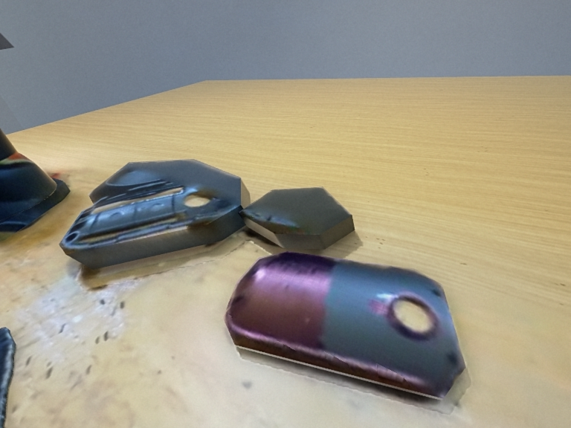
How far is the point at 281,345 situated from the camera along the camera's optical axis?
2.59 inches

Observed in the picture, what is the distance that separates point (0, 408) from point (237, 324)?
0.060 metres

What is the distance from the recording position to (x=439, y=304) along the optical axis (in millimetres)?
72

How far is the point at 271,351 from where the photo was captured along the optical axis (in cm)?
6.6

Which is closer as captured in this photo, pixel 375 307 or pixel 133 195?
pixel 375 307

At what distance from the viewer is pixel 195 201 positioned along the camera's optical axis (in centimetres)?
10.5

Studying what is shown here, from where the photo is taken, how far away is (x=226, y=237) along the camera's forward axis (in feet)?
0.367

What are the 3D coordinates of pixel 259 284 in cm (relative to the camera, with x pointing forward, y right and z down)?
(7.9, -0.8, 2.2)

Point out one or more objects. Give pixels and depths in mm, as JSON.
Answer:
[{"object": "dark grey pentagonal block", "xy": [294, 212], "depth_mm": 97}]

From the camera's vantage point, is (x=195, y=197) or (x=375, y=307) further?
(x=195, y=197)

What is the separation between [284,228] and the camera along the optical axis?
0.305 feet

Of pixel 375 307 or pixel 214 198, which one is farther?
pixel 214 198

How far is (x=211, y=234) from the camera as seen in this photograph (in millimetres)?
104

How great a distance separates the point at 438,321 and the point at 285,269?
0.147 ft

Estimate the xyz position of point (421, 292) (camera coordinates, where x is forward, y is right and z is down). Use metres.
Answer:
(0.073, 0.039, 0.023)

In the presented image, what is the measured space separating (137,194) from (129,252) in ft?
0.092

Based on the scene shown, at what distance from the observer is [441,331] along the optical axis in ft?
0.212
